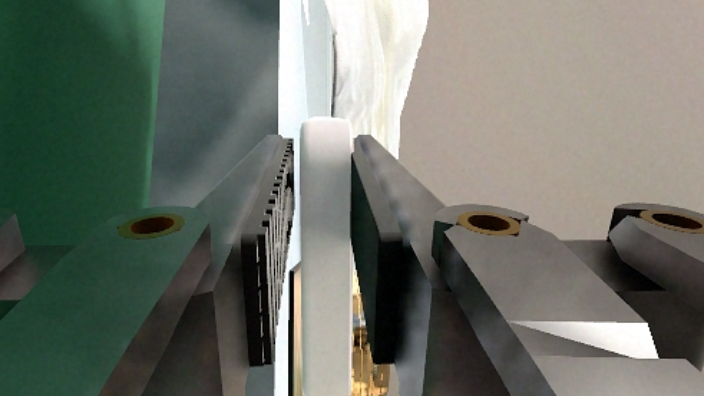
whats closer to the camera the point at x=620, y=319 or the phone @ x=336, y=266
The point at x=620, y=319.
I want to know how far the point at x=469, y=389 is from the camera.
41 mm.
Compute the depth of the point at x=344, y=210 in camera coordinates.
93 mm.
Compare the depth of the point at x=357, y=32 and the point at x=311, y=98; which is closer to the camera?
The point at x=357, y=32.
Is the point at x=347, y=20 or is the point at x=442, y=276 the farther one from the camera?
The point at x=347, y=20.
Taking depth into account, what's the distance between the phone @ x=336, y=266 and the point at x=344, y=210?
14 mm.
